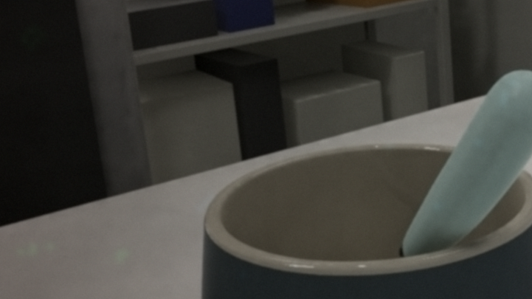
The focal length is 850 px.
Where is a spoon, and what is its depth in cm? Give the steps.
Location: (471, 164)
Opposite edges: (451, 155), (508, 189)
Apparent size = sqrt((508 - 451)^2 + (189 - 155)^2) = 66 px
Actual size: about 1.2 cm
Distance from the camera = focal length * actual size / apparent size = 850 * 1.2 / 66 = 15.5 cm
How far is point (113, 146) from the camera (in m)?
0.656
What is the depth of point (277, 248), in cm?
22.9
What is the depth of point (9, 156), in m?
0.624
